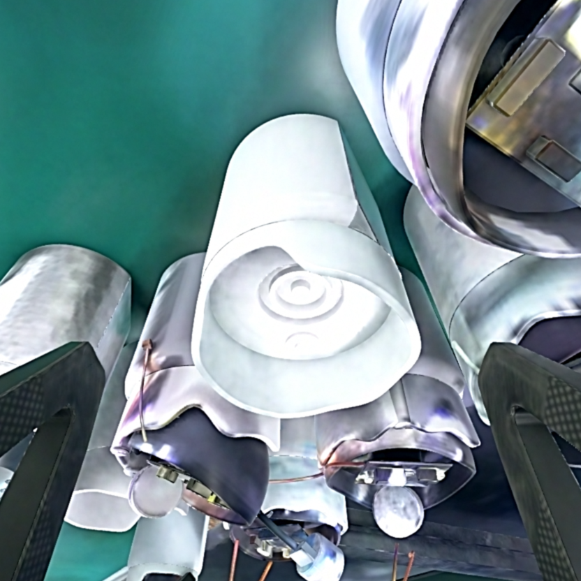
Prompt: I'd like to know how much farther the point at (133, 565) is than the point at (190, 82) from where the camera is. Measure in centimeters.
Response: 28.0 cm.

Prompt: Camera-to-white housing at (293, 274) range? Measure in centimeters.
Response: 16.0 cm.

Prompt: Which object, the point at (106, 68) or the point at (42, 234), has more distance to the camera?
Response: The point at (42, 234).

Prompt: please estimate depth for the point at (79, 119)
Measure in centimeters.
Response: 19.9 cm.

Prompt: How distant is the shell at (402, 467) from the white housing at (293, 274)? Measure in centimeters.
Response: 10.8 cm.

Prompt: Estimate the camera's range to the shell at (402, 467). Measure in centimeters.
Response: 18.7 cm.

